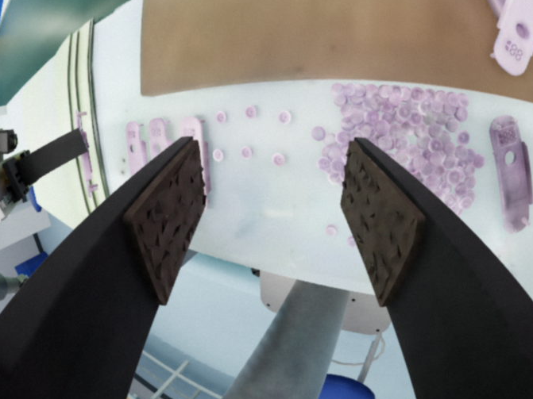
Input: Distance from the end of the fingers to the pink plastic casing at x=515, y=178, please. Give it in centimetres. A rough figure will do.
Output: 19 centimeters.
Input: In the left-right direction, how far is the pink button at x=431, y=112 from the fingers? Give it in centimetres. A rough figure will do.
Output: Right: 11 centimeters.
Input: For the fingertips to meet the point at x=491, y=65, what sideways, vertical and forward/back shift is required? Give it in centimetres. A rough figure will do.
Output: Right: 15 centimeters, up: 6 centimeters and forward: 7 centimeters.
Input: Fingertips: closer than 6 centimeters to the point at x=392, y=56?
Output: No.
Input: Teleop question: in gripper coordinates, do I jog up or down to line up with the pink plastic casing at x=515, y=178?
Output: Down.
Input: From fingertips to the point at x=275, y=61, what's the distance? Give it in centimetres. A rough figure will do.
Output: 13 centimeters.
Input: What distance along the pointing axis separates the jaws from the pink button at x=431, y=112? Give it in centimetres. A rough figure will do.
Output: 8 centimeters.
